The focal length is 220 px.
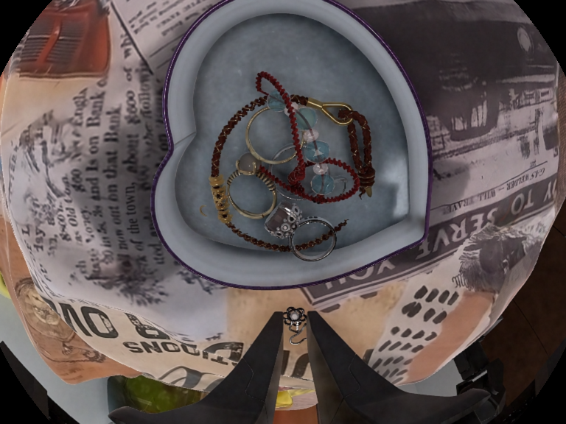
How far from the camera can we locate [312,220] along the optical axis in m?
0.08

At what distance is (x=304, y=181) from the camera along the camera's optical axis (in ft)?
0.25

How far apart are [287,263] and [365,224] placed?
0.132ft

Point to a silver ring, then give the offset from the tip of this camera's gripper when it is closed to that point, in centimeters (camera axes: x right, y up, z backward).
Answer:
[275, 221], offset (-0.8, 4.7, 1.6)

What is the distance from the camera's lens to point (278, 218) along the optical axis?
0.251 ft

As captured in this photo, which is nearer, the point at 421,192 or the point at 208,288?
the point at 421,192

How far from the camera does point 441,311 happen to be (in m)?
0.12

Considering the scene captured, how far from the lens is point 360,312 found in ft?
0.44

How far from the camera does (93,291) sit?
9.1 centimetres

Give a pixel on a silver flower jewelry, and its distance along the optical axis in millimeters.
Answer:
[295,316], 88 millimeters

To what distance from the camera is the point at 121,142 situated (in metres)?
0.08

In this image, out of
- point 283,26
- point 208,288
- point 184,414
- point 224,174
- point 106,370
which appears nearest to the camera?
point 184,414

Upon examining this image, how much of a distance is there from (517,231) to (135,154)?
25.6 centimetres

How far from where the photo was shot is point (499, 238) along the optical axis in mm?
101

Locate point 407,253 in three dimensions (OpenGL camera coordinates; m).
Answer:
(0.076, -0.025, -0.114)

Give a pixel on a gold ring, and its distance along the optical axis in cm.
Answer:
[258, 157], 6.7 cm

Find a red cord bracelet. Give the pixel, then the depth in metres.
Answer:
(280, 98), 0.054 metres

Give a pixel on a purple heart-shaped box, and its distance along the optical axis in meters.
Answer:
(227,269), 0.095 meters

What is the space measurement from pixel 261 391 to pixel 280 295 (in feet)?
0.29

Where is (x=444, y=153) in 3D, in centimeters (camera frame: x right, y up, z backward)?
(7.7, 2.8, -8.1)

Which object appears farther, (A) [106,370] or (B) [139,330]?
(A) [106,370]

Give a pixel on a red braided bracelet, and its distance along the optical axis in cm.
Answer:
(365, 185), 7.3 cm

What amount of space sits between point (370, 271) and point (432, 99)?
101mm
